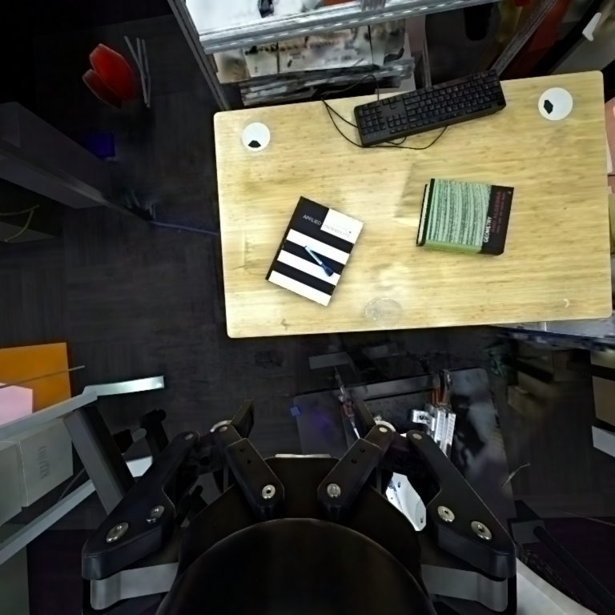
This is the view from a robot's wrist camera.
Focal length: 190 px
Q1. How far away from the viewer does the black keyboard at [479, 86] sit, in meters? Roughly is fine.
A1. Estimated at 0.57m.

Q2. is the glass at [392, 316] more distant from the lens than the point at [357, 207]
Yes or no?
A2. No

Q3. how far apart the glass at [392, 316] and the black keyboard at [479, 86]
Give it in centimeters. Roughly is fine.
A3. Around 75cm, point to point.

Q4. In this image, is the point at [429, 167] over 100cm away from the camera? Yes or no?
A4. No

